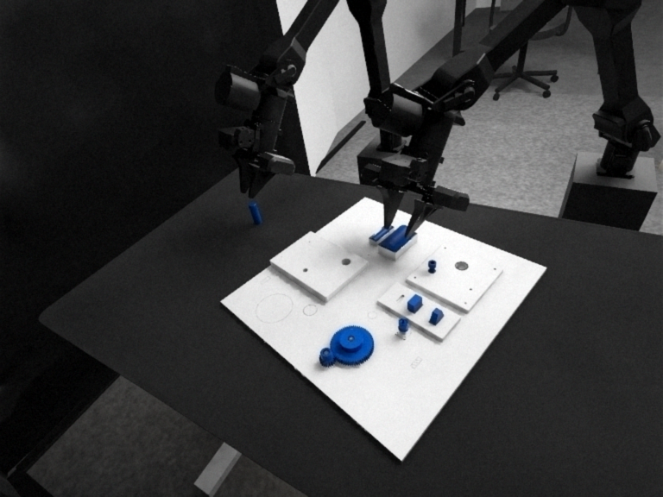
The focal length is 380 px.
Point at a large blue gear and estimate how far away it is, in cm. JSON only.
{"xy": [342, 353], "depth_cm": 52.2}
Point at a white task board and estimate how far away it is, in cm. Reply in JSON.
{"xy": [411, 379], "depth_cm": 48.9}
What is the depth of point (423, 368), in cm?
49.9
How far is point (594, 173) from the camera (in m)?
0.789
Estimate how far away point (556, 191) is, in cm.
202.4
